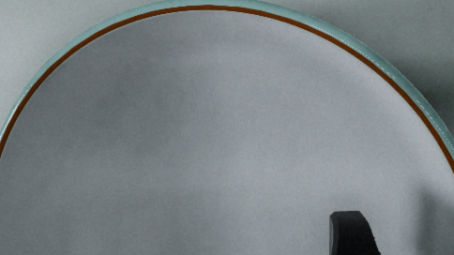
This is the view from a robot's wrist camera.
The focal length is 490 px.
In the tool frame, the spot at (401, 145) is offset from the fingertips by 0.8 centimeters left, 1.9 centimeters up and 1.4 centimeters forward.
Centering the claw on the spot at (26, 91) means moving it 10.4 centimeters left and 3.3 centimeters up.
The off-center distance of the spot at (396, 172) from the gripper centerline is 0.8 centimeters left.
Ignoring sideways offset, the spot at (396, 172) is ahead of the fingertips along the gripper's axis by 1.6 centimeters.
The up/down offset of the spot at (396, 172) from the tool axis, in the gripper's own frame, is 1.0 centimeters up.
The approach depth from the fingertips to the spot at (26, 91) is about 1.6 centimeters.
